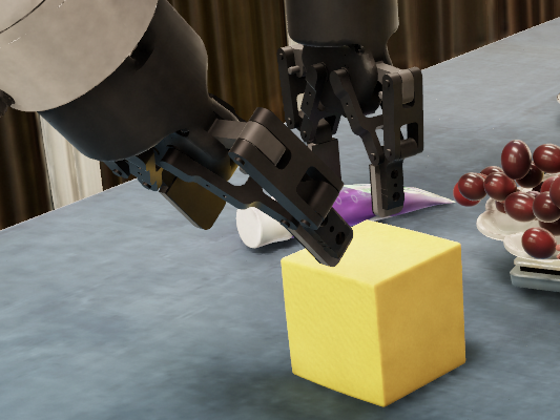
Let me know the depth of the yellow cube at <413, 281>.
[A] 1671 mm [B] 775 mm
Answer:
B
At what distance from the camera does the spot at pixel <30, 408> appear?
[A] 169 mm [B] 808 mm [C] 77 mm [D] 370 mm
Answer:
B
Which has more distance from the camera: the spot at pixel <235, 187> or the spot at pixel <456, 117>?
[A] the spot at pixel <456, 117> [B] the spot at pixel <235, 187>
Answer:
A
